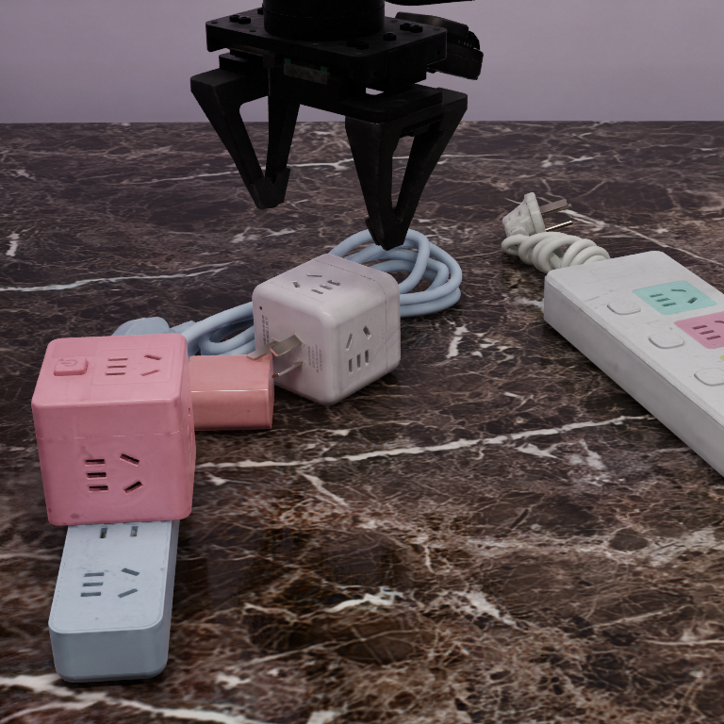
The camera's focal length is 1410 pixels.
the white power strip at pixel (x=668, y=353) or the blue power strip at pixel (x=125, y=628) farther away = white power strip
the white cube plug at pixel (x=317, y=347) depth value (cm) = 71.0
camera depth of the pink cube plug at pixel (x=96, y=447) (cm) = 57.1
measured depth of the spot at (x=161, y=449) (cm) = 57.3
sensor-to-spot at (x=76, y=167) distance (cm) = 105.5
